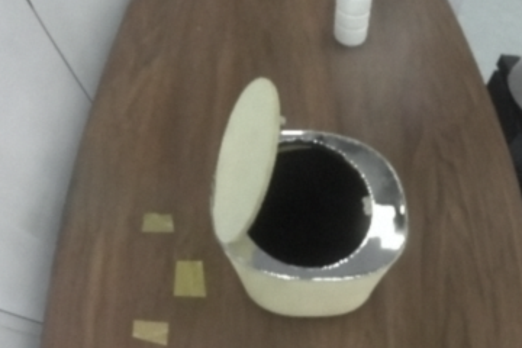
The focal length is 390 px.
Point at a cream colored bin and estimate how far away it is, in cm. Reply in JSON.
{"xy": [232, 200], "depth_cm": 22.5}
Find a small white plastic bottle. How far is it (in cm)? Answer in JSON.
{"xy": [357, 19], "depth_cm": 50.5}
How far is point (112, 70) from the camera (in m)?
0.573
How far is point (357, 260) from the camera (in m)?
0.268
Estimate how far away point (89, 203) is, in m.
0.466
